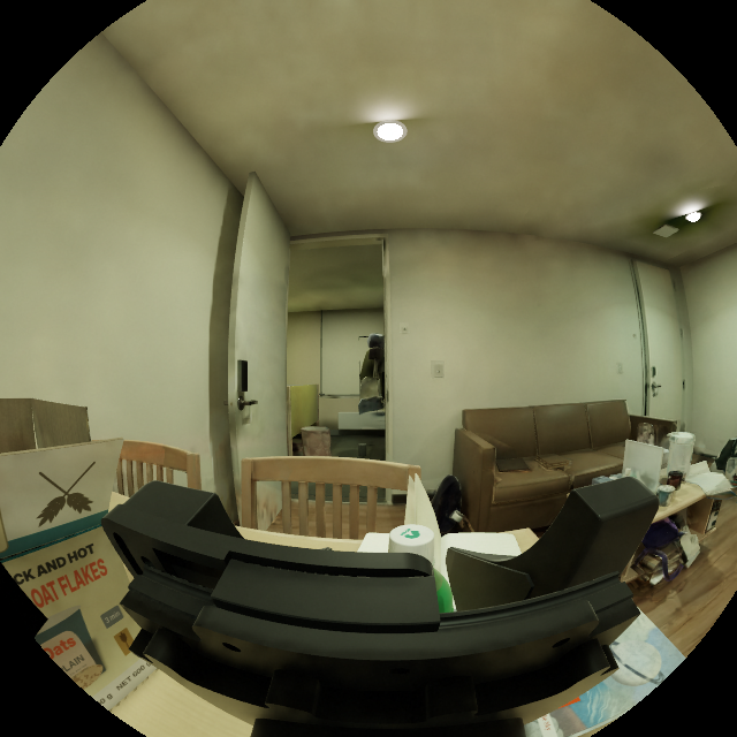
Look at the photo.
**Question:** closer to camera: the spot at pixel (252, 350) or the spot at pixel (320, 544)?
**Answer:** The spot at pixel (320, 544)

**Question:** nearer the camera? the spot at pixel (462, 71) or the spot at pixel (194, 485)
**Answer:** The spot at pixel (194, 485)

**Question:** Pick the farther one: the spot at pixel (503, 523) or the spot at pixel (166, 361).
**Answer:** The spot at pixel (503, 523)

